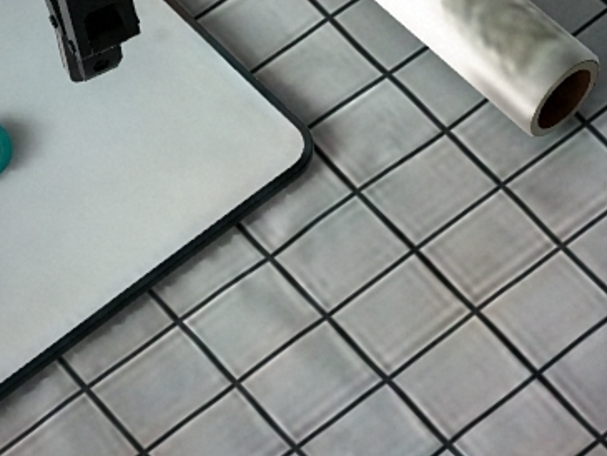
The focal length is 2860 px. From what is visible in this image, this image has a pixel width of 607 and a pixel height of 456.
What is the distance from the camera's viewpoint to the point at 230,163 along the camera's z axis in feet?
3.92

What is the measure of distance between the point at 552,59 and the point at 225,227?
0.15m

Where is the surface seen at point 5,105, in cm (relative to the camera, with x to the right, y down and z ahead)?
(-12.6, -5.2, 121.5)

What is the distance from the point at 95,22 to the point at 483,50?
210 millimetres

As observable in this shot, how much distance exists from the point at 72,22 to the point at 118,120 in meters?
0.19

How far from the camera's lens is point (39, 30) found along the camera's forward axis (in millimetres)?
1234

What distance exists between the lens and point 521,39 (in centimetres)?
117.7

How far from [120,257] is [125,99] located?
0.08m

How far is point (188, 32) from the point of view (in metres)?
1.23

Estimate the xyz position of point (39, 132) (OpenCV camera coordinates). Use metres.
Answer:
(-0.112, -0.040, 1.207)

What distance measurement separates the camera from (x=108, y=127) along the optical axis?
1207 mm

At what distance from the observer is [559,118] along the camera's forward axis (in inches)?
47.21

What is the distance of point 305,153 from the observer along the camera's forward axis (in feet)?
3.92

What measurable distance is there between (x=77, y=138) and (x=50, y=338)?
9.5 centimetres

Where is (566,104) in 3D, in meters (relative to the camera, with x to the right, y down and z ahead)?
(0.111, -0.052, 1.201)

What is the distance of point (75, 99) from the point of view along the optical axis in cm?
121.5

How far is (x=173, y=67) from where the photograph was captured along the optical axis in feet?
4.00

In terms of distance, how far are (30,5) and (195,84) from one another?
0.08m
